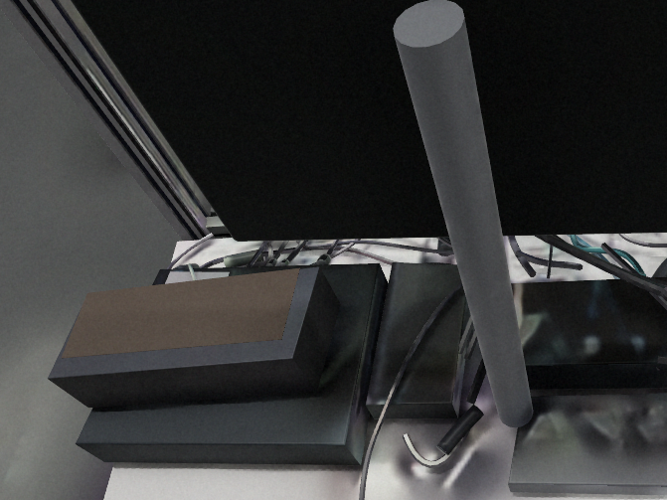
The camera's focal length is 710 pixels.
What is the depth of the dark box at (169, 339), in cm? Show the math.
Real size ≈ 25.7 cm
Opposite edges: (62, 347), (333, 328)
Size in pixels = sqrt((333 - 62)^2 + (347 - 328)^2) = 272 px
Distance = focal length * real size / size in pixels = 710 * 25.7 / 272 = 67.1 cm
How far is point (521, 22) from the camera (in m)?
0.344
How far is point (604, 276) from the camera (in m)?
0.731
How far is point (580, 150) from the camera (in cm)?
41.1
